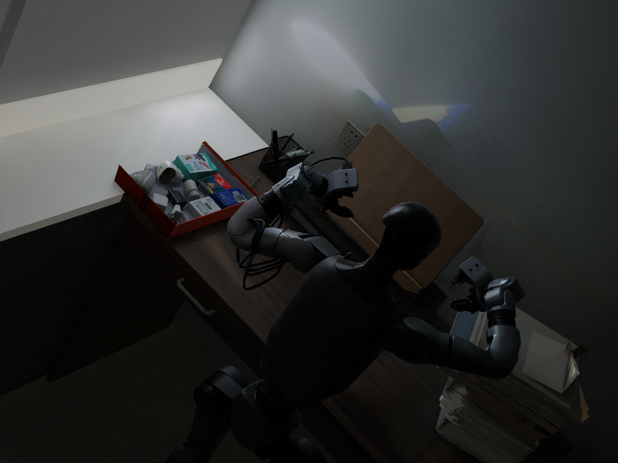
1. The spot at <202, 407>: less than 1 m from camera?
Nope
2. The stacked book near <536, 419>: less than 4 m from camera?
Yep
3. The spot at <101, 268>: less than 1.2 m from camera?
Nope
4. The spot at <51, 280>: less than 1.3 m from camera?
Nope
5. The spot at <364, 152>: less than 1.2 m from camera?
Nope
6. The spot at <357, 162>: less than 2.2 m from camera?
Nope
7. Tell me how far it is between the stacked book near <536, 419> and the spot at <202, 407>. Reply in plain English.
I'd say 0.75 m.
